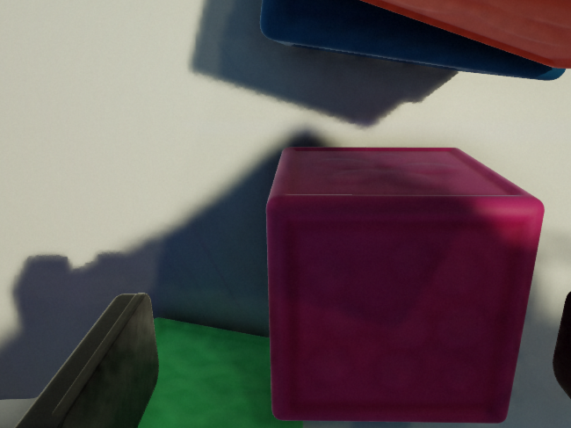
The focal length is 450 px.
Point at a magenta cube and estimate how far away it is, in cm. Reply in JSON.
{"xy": [400, 327], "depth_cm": 9.4}
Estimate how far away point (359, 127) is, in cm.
13.5
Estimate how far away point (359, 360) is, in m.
0.097
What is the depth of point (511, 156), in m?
0.137
